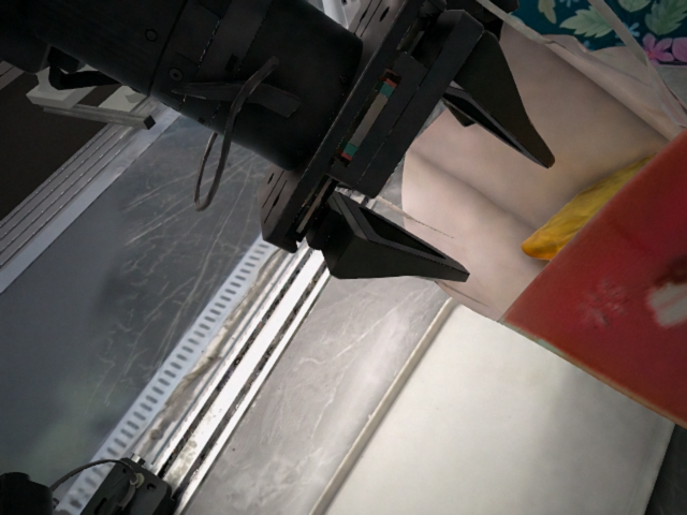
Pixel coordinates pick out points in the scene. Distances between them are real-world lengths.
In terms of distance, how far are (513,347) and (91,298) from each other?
54.3 cm

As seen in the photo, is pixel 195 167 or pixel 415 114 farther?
pixel 195 167

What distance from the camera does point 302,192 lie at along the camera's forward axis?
17.4cm

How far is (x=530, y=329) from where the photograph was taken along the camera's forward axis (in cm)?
21.7

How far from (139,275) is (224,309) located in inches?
6.22

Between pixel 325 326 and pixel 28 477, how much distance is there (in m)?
0.301

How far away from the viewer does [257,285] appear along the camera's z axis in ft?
2.019

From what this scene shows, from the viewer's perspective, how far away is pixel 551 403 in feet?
1.462

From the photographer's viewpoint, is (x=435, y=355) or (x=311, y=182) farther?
(x=435, y=355)

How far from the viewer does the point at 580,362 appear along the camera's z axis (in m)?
0.229

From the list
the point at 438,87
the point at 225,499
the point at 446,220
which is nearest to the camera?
the point at 438,87

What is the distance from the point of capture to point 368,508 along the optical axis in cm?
43.0

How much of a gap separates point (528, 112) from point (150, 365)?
486 mm

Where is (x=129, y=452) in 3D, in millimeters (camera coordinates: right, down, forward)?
(-225, 205, 520)

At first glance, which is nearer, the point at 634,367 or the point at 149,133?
the point at 634,367

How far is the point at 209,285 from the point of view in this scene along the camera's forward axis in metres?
0.642

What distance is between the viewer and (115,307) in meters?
0.653

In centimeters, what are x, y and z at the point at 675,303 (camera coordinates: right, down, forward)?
(14.4, 2.0, 21.5)

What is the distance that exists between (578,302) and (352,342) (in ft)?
1.141

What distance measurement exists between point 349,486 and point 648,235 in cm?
34.7

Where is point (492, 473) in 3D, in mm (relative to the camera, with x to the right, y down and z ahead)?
(127, 184, 422)

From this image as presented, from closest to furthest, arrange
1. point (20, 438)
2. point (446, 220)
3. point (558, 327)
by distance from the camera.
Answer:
point (558, 327)
point (446, 220)
point (20, 438)

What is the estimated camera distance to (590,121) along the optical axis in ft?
1.226
